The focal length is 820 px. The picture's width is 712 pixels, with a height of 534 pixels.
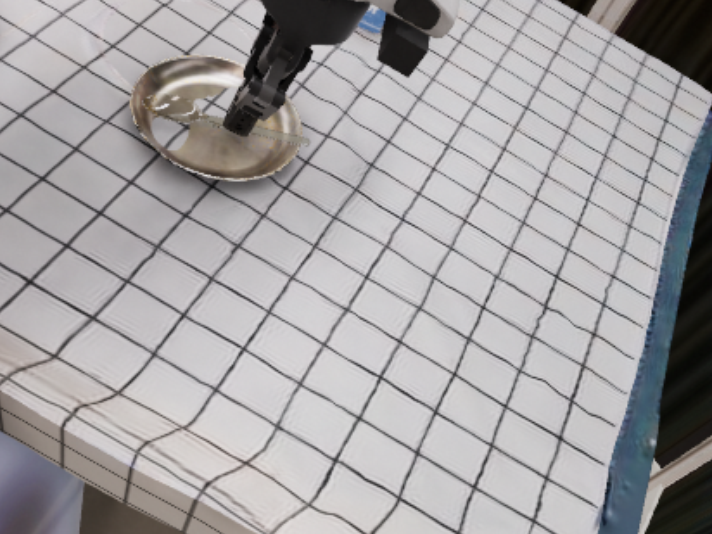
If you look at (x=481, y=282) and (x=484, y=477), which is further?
(x=481, y=282)

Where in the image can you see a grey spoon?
(166,102)

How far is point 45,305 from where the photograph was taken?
0.557m

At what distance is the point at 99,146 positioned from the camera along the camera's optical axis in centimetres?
64.6

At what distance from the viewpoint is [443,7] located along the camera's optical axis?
1.776 feet

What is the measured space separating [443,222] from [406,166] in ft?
0.212

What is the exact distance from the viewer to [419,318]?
2.108 feet

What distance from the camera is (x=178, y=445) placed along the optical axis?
52.6 cm

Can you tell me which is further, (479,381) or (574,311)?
(574,311)

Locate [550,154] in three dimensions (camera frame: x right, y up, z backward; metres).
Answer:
(0.194, 0.111, -0.812)

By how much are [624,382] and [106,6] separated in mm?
548

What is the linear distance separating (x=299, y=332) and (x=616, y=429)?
0.263 m

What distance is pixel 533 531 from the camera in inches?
22.14

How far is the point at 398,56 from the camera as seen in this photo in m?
0.557

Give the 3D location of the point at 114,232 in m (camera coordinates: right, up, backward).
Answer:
(-0.173, 0.024, -0.607)

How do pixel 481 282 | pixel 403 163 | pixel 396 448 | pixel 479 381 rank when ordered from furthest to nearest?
pixel 403 163 > pixel 481 282 > pixel 479 381 > pixel 396 448

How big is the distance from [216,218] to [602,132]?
439mm

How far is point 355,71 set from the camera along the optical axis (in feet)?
2.588
